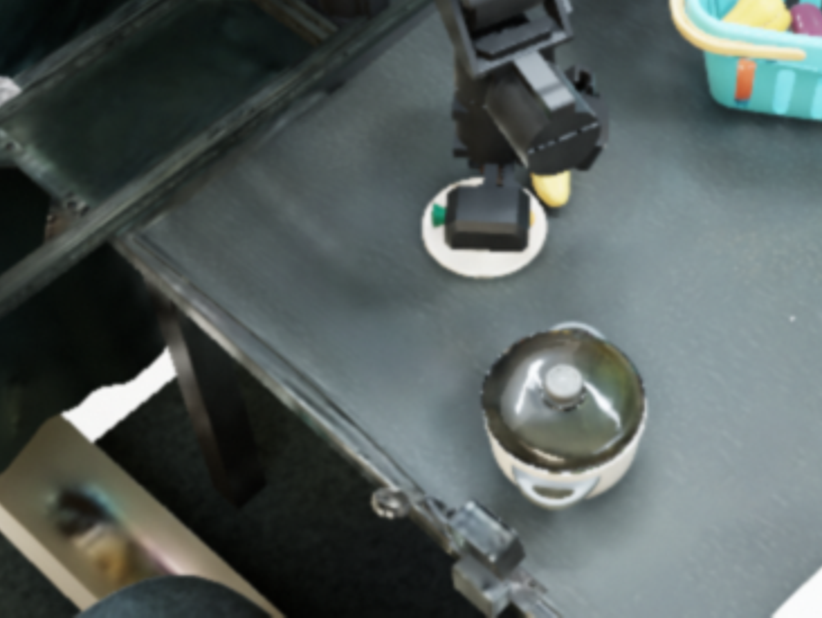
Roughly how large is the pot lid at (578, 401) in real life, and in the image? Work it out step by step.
Real size ≈ 11.5 cm
Edge pixels: (480, 401), (644, 401)
Size in pixels = 644 - 480 = 164 px
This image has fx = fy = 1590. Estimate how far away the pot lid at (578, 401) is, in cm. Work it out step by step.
Distance from the camera = focal length · real size / size in pixels = 1590 · 11.5 / 164 = 111.5 cm
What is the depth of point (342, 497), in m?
2.000
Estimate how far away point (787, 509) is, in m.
1.131
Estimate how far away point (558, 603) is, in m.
1.094
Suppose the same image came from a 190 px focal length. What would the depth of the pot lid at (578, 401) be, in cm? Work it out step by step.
Distance from the camera = focal length · real size / size in pixels = 190 · 11.5 / 164 = 13.3 cm
